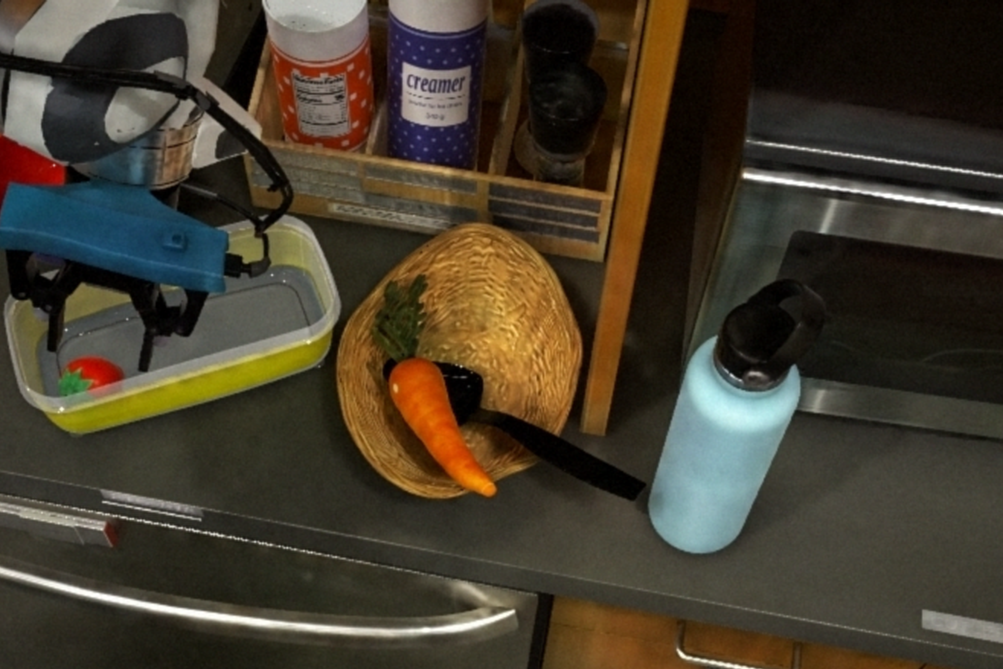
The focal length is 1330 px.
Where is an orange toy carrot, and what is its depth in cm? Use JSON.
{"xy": [427, 406], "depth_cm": 93.9}
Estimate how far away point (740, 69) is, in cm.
90.9
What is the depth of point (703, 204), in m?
1.049
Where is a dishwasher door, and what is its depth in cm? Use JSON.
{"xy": [363, 637], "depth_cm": 102.4}
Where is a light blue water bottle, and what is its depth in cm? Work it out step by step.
Location: (717, 436)
Edge pixels: (668, 431), (768, 468)
Size in the image = sqrt((768 - 668)**2 + (468 - 431)**2) = 107 px
Physical size ~ 7.0 cm
Depth = focal length * physical size / size in the image = 1330 * 7.0 / 107 = 87.0 cm
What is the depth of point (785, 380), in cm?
81.5
